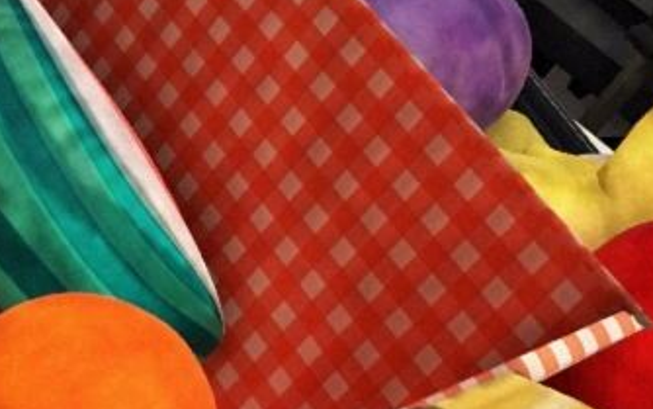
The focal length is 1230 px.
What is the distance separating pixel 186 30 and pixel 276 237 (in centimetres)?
5.8

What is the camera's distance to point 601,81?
59.7cm

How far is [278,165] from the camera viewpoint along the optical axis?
0.937 ft

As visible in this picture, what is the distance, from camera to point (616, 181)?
1.279ft

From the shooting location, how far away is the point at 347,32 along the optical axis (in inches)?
10.95

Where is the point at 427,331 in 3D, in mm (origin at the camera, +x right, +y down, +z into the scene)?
(22, 27, 263)

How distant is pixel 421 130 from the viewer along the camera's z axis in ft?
0.875

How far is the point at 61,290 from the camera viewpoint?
26.4 centimetres

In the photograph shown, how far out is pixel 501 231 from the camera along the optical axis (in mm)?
256

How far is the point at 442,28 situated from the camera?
389mm

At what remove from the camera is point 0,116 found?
265mm

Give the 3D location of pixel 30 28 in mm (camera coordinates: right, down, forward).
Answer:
(-67, -40, 280)

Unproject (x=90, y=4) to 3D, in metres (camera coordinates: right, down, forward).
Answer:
(-0.061, -0.052, 0.319)
